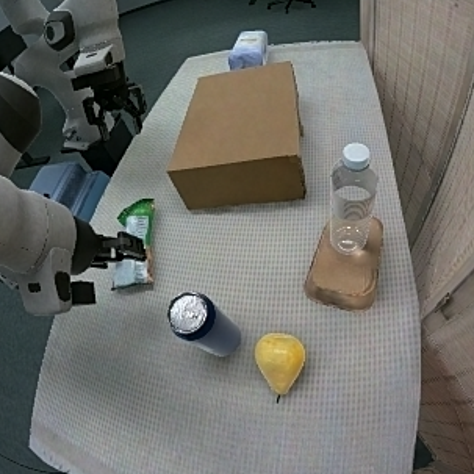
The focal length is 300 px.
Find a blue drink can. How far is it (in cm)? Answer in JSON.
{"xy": [183, 316], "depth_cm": 34.0}
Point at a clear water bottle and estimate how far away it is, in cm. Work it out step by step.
Pixel: (357, 204)
Opposite edges: (330, 205), (373, 205)
Size in pixels = 373 - 330 = 43 px
Physical size: about 5.5 cm
Distance from the camera = focal length * physical size / size in pixels = 300 * 5.5 / 43 = 38.4 cm
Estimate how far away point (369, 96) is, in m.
0.795
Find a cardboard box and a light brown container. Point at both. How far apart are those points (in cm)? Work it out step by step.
Cardboard box: at (216, 149), depth: about 55.7 cm
Light brown container: at (352, 280), depth: about 44.6 cm
Offset across the image: about 31.9 cm
Depth offset = 55.7 - 44.6 = 11.1 cm
Straight-line distance = sqrt(offset across the image^2 + depth offset^2) = sqrt(31.9^2 + 11.1^2) = 33.8 cm
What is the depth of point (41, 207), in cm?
23.6
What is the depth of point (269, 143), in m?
0.545
